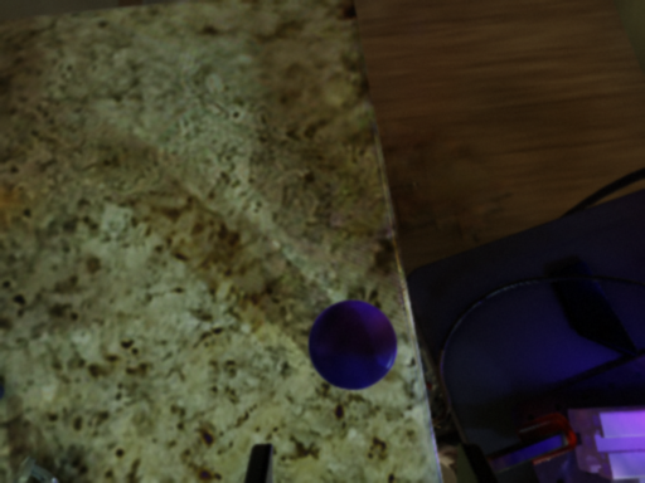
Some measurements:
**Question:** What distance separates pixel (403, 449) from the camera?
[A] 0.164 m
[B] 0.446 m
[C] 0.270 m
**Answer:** C

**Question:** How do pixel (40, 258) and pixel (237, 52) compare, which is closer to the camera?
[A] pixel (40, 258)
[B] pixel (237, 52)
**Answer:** A

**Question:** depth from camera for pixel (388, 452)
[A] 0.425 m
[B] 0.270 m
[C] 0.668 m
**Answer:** B

